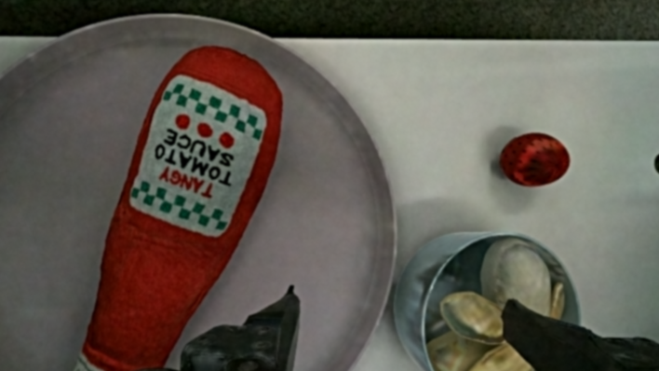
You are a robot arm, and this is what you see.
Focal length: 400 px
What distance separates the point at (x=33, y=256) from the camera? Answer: 24 cm.
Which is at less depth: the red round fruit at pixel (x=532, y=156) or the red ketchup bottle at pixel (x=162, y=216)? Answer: The red ketchup bottle.
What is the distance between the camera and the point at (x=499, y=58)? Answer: 33 cm.
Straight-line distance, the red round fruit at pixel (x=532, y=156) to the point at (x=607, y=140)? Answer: 11 cm.
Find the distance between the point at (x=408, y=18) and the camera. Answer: 95 cm.
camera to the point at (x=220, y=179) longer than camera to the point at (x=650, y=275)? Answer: No.
